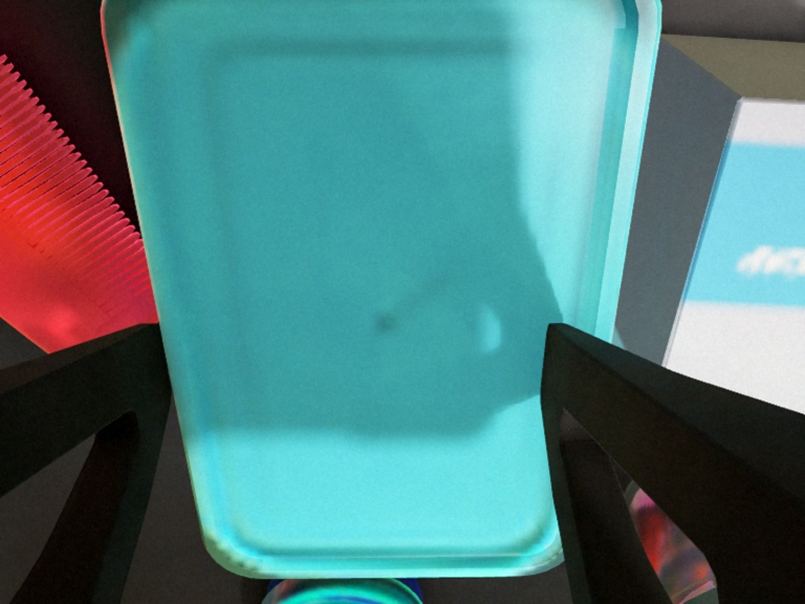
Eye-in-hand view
<question>What is the depth gap between the gripper fingertips and the red comb at (74,294), along the approach direction only?
a: 2 centimetres
b: 7 centimetres
c: 5 centimetres
d: 3 centimetres</question>
<answer>d</answer>
<question>How much more forward travel do the fingers need to be level with the point at (124,295)?
a: 3 centimetres
b: 7 centimetres</question>
<answer>a</answer>
<question>Is the point at (109,261) within a radius of 12 centimetres around the gripper fingertips?
a: Yes
b: No</question>
<answer>a</answer>
<question>how much further does the gripper need to advance to be level with the point at (112,249)
a: 5 centimetres
b: 3 centimetres</question>
<answer>b</answer>
<question>How far does the red comb at (74,294) sit to either side of the jaws?
a: right by 6 centimetres
b: left by 6 centimetres</question>
<answer>b</answer>
